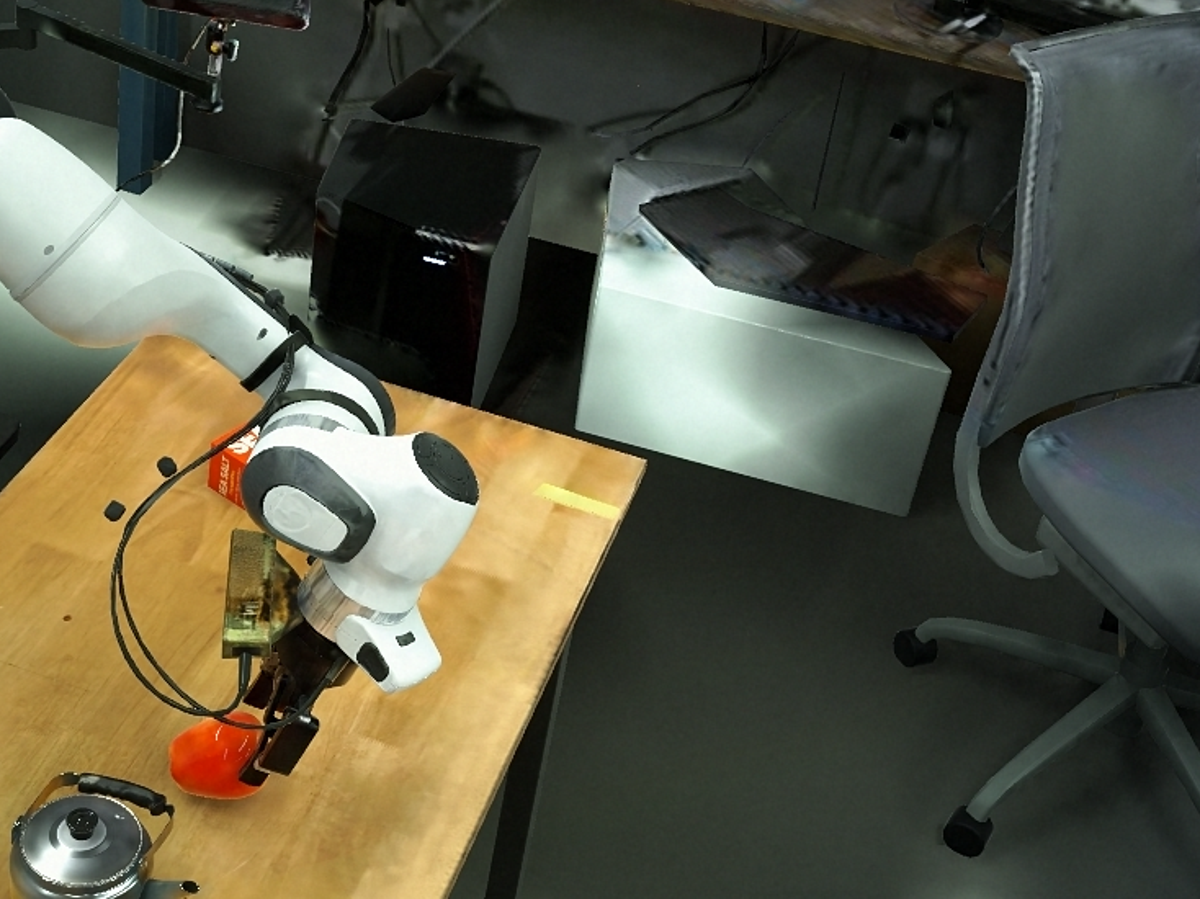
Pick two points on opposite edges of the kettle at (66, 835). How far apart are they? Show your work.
Actual span ≈ 12.5 cm
Opposite edges: (11, 835), (169, 835)
Apparent span = 169 − 11 = 158 px
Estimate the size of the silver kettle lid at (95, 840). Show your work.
Actual span ≈ 9.6 cm
Opposite edges: (19, 840), (143, 840)
Apparent span = 143 − 19 = 124 px
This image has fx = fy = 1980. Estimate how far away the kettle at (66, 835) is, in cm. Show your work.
Distance from the camera = focal length × actual span / apparent span = 1980 × 12.5 / 158 = 156.6 cm
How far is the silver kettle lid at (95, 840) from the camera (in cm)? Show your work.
Distance from the camera = focal length × actual span / apparent span = 1980 × 9.6 / 124 = 153.3 cm
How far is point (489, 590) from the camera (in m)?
1.995
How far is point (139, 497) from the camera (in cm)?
204.7
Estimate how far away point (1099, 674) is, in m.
2.960
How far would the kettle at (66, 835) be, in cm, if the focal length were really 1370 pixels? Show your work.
Distance from the camera = focal length × actual span / apparent span = 1370 × 12.5 / 158 = 108.4 cm
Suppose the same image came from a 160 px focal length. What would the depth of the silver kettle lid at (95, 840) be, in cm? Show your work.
Distance from the camera = focal length × actual span / apparent span = 160 × 9.6 / 124 = 12.4 cm
